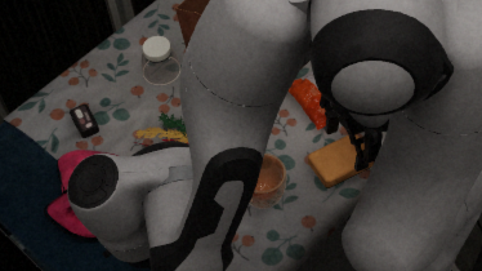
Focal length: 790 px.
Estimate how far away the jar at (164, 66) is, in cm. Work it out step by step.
Physical span ≈ 7.5 cm
Edges: (141, 71), (180, 63)
Span in the image = √((180 - 141)² + (71 - 63)²) = 40 px
Distance = focal length × physical span / span in the image = 790 × 7.5 / 40 = 148.1 cm
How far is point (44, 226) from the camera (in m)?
1.374
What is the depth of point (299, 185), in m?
1.377
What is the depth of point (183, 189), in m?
0.943
